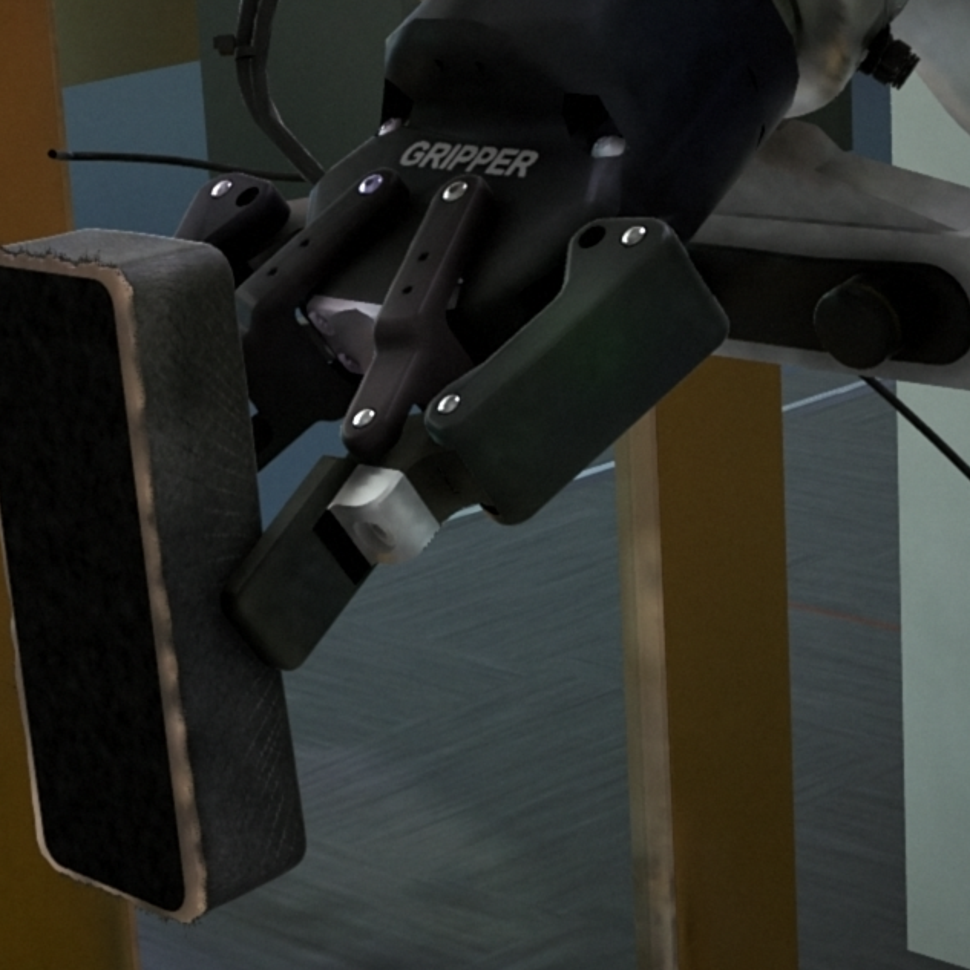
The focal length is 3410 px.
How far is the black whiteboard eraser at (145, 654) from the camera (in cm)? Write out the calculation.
Real size ≈ 13.2 cm
Endpoints: (90, 228), (180, 922)
Size in the image = sqrt((180 - 90)^2 + (922 - 228)^2) = 700 px
Depth = focal length * real size / size in the image = 3410 * 13.2 / 700 = 64.3 cm
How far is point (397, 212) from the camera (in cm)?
68.9
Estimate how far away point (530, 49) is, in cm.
66.9
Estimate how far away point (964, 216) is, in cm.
71.3
